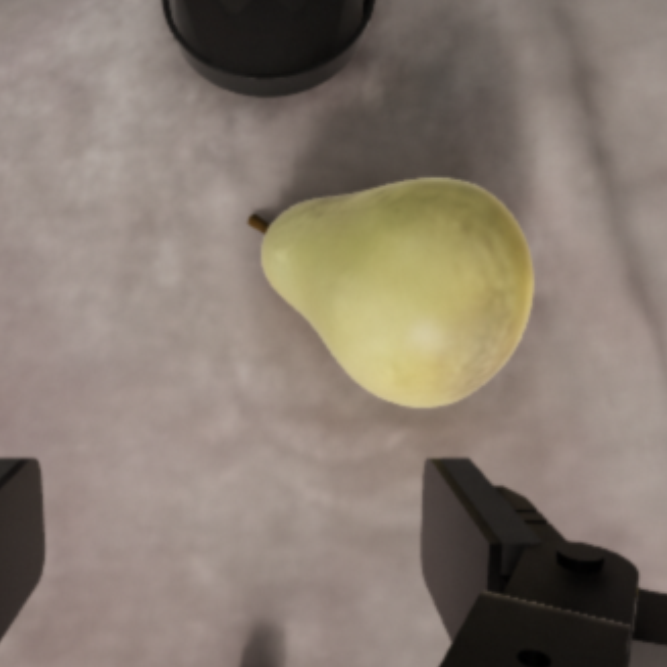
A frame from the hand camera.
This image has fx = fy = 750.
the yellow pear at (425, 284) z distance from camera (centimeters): 20.1
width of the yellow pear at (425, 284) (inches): 2.8
